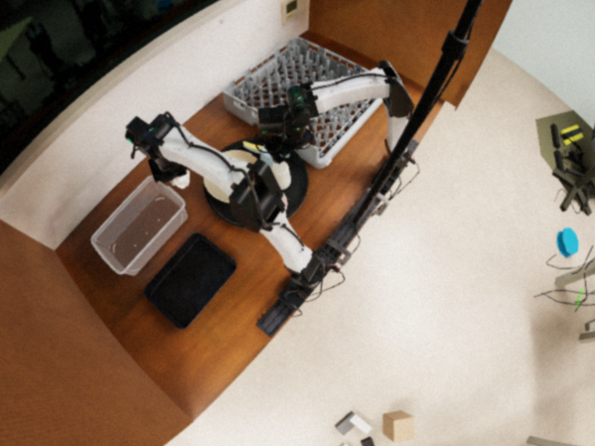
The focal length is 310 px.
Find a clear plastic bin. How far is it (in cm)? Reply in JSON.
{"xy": [131, 242], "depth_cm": 100.7}
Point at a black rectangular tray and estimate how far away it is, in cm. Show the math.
Pixel: (197, 284)
Endpoints: (161, 312), (219, 247)
Size in pixels = sqrt((219 - 161)**2 + (312 - 247)**2) = 87 px
Real size ~ 27.4 cm
Distance from the camera = focal length * real size / size in pixels = 310 * 27.4 / 87 = 97.6 cm
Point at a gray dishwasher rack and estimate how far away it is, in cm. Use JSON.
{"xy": [303, 51], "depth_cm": 131.3}
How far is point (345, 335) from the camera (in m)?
1.504
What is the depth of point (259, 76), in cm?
117.1
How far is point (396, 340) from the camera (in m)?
1.460
